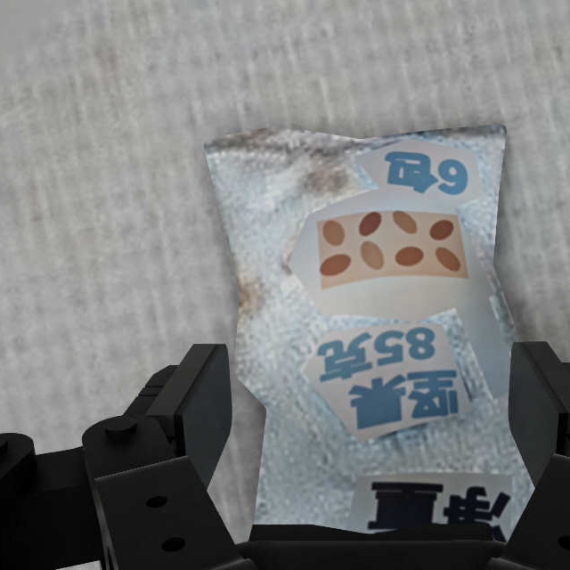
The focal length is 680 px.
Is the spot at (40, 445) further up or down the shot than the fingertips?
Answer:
Down
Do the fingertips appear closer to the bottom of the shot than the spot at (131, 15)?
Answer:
Yes
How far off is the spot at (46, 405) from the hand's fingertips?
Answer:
0.153 m
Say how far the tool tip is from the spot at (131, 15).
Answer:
0.184 m
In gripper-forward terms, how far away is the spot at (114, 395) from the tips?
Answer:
0.086 m
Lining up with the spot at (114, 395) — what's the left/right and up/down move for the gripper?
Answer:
Left: 0.093 m, then down: 0.045 m
